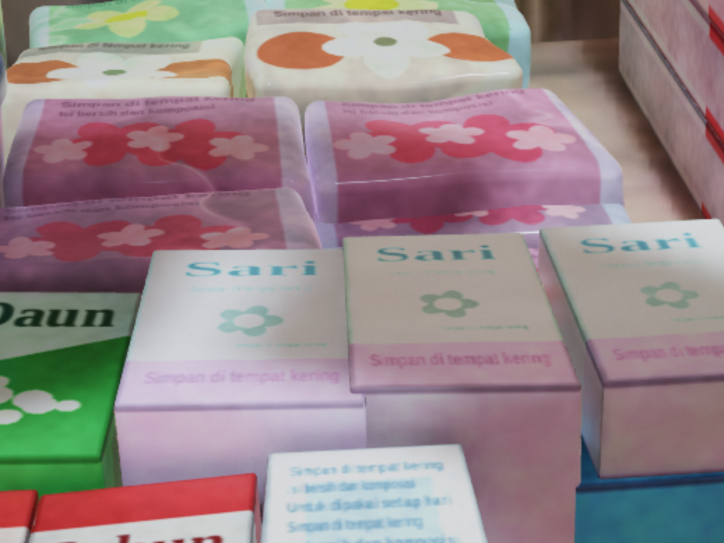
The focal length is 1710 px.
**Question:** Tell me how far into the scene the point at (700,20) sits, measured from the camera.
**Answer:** 564 mm.

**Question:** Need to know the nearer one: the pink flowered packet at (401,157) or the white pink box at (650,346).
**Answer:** The white pink box.

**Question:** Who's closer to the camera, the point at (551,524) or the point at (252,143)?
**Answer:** The point at (551,524).

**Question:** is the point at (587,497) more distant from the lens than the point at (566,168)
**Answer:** No.

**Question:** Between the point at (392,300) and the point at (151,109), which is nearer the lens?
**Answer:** The point at (392,300).

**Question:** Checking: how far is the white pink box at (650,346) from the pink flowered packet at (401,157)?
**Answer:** 164 mm.

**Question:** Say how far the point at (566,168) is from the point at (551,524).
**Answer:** 167 mm.

